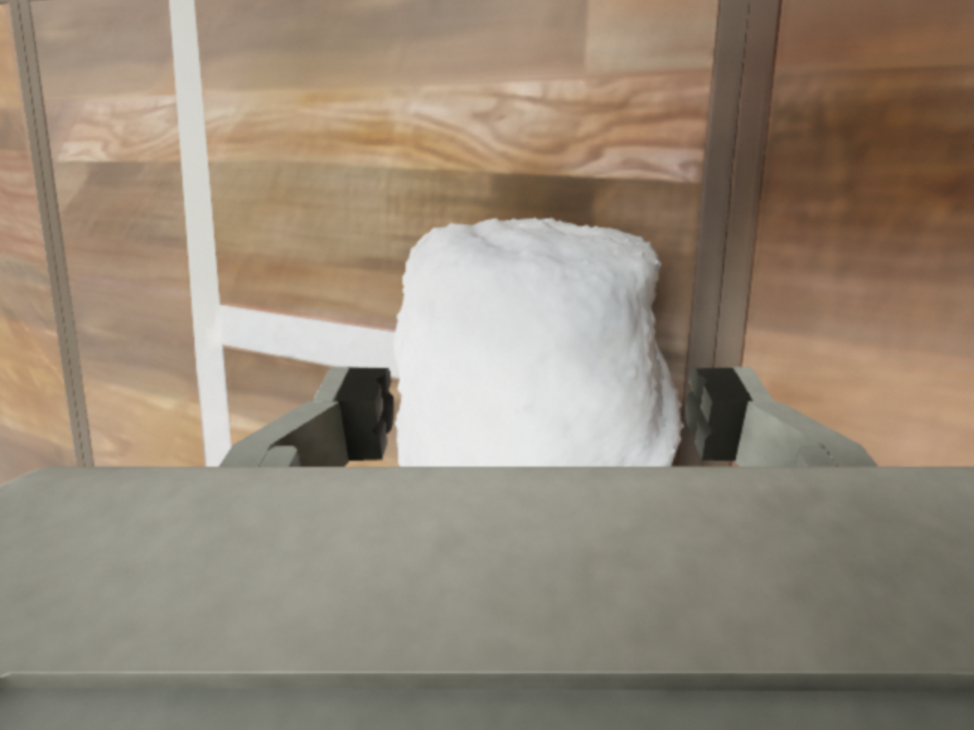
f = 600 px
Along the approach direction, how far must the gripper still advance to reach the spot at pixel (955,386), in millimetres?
48 millimetres
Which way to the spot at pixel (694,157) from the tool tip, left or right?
Right
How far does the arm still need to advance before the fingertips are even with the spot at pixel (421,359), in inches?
1.4 inches
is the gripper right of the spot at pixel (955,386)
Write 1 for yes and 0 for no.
0
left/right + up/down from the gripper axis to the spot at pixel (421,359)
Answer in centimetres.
Left 3.8 centimetres; down 1.4 centimetres
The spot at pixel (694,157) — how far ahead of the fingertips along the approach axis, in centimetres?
10.7 centimetres
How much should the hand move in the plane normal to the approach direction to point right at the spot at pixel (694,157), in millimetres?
Right 65 millimetres; up 36 millimetres
